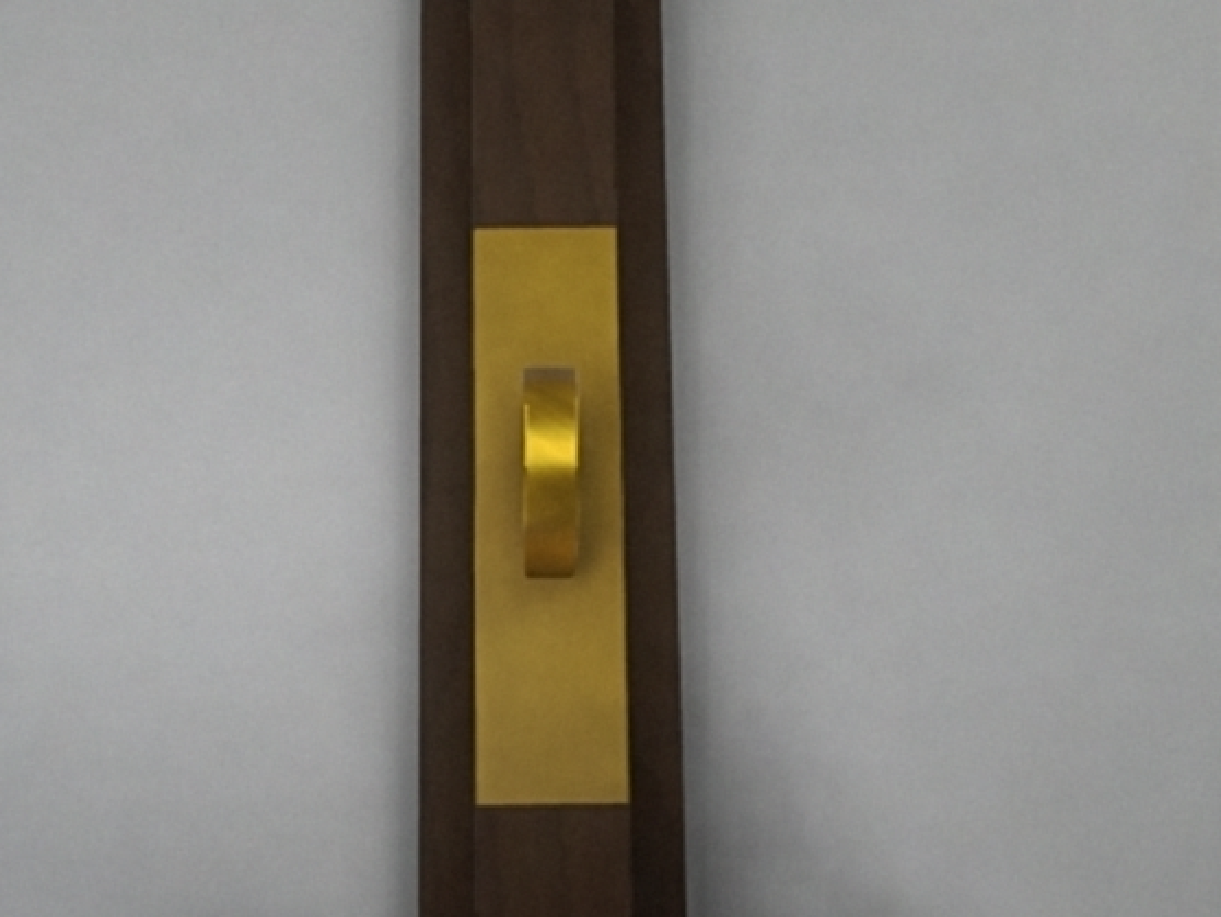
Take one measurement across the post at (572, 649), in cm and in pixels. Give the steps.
Actual size ≈ 2.2 cm
Edges: (420, 649), (680, 649)
Size in the image = 680 − 420 = 260 px
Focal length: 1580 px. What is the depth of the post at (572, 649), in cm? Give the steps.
Distance = focal length × actual size ÷ size in the image = 1580 × 2.2 ÷ 260 = 13.4 cm
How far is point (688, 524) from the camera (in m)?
0.141
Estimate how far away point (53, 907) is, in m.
0.135
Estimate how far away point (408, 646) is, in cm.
13.9
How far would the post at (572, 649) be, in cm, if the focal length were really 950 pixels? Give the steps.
Distance = focal length × actual size ÷ size in the image = 950 × 2.2 ÷ 260 = 8.0 cm
